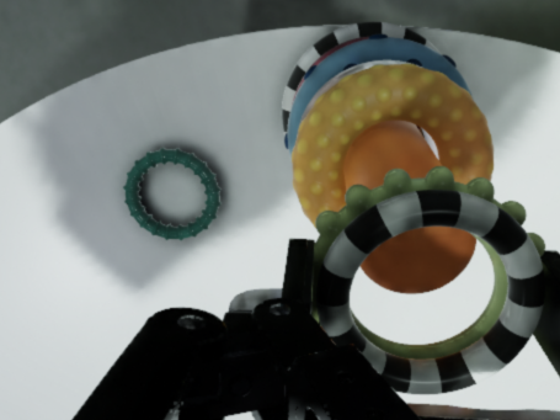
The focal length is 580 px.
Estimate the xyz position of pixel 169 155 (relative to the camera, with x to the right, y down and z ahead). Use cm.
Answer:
(-6.9, -3.4, 36.1)

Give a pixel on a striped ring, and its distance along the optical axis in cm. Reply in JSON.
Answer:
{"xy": [494, 221], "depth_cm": 13.8}

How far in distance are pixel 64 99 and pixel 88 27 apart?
1071mm

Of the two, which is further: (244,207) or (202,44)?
(244,207)

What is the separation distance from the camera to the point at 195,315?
11.8 cm

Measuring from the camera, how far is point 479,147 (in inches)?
9.30

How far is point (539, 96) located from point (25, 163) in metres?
0.327

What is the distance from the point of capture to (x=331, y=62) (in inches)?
10.81

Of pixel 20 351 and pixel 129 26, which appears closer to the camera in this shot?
pixel 20 351

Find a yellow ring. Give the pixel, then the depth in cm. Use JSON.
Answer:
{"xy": [406, 102], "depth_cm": 23.0}

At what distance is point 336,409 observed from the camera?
86 mm

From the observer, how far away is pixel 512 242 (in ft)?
0.458

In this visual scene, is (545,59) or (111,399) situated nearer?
(111,399)

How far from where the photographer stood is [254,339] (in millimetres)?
120

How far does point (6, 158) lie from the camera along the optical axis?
0.380m

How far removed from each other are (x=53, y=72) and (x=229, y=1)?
1.474ft

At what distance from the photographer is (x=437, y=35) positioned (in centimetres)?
33.6

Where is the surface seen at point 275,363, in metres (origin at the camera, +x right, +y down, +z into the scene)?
(-0.001, 0.029, 0.109)

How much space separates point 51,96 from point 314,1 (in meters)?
1.019

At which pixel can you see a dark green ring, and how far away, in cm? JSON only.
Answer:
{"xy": [166, 157], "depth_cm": 36.1}
